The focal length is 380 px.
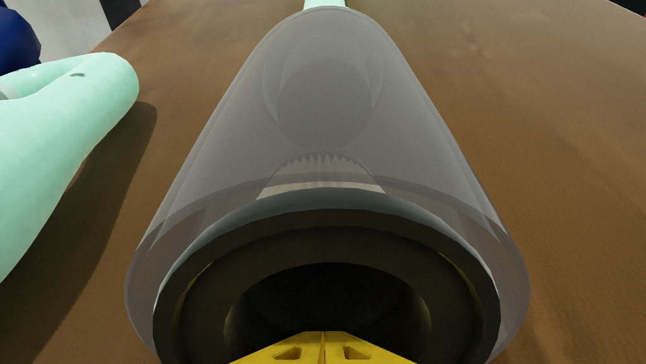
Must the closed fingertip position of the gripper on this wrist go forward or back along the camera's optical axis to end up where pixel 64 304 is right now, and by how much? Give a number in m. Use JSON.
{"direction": "forward", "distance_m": 0.046}

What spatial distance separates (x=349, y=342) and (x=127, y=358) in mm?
81

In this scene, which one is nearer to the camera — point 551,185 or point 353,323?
point 353,323

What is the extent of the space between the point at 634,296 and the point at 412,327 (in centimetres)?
8.9

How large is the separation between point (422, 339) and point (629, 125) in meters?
0.19

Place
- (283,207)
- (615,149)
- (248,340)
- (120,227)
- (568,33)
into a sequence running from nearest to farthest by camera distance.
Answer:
1. (283,207)
2. (248,340)
3. (120,227)
4. (615,149)
5. (568,33)

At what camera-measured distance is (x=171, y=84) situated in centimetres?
27.3

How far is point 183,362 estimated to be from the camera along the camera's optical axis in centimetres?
8.3

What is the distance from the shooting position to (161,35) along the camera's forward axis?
1.165 feet

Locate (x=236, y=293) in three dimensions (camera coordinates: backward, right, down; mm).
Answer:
(-74, -17, 21)

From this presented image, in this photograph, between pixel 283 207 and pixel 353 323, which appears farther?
pixel 353 323

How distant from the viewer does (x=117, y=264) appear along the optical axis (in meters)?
0.15

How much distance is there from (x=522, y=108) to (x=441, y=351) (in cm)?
18.1

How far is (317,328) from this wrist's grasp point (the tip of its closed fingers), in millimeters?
15

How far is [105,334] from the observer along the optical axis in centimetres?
12.7

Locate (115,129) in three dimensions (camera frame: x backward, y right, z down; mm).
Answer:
(-229, -123, -31)

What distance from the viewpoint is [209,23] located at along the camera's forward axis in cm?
37.3

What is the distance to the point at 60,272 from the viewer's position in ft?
0.49

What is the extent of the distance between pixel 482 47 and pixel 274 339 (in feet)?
0.90

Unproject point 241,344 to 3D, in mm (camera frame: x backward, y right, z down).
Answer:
(-90, -19, 38)

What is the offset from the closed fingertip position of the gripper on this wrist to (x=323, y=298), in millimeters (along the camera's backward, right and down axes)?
(-20, 0, -6)

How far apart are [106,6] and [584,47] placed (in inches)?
25.52

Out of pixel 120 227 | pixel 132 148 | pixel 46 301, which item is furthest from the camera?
pixel 132 148

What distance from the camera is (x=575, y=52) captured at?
0.28 metres

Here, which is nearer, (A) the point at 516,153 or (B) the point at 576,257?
(B) the point at 576,257

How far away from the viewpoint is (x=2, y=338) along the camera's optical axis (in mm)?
128

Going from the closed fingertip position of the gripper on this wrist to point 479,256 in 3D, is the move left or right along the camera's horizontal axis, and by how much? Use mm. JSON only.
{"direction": "right", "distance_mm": 28}
